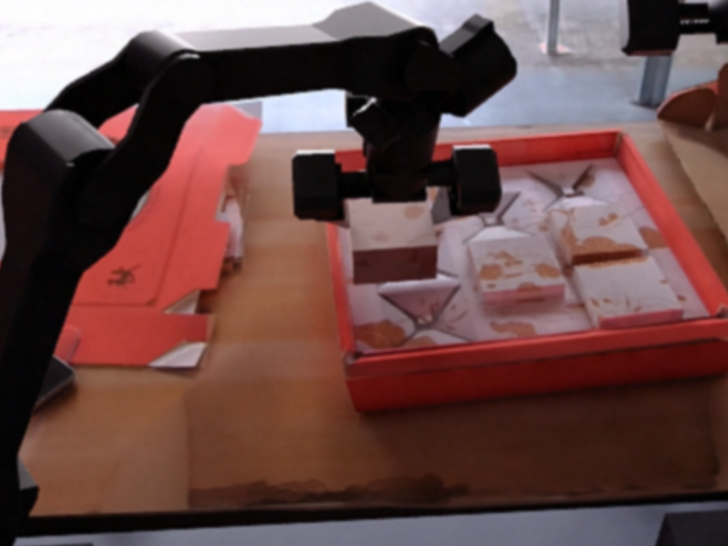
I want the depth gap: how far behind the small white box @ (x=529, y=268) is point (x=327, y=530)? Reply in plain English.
Point (x=327, y=530) sits deeper in the scene than the small white box @ (x=529, y=268), by 66.1 centimetres.
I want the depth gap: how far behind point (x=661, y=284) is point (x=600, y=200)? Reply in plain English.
Point (x=600, y=200) sits deeper in the scene than point (x=661, y=284), by 14.6 centimetres.
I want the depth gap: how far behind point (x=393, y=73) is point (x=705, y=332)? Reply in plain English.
Point (x=705, y=332) sits deeper in the scene than point (x=393, y=73), by 19.1 centimetres.
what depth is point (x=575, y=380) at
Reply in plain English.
Point (x=575, y=380) appears at a camera distance of 84.4 centimetres.
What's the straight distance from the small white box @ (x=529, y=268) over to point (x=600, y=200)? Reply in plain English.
The real-world distance between the small white box @ (x=529, y=268) and point (x=600, y=200) is approximately 17.7 centimetres.
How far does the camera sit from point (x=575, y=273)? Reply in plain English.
The camera is separated from point (x=575, y=273) by 91.0 centimetres.
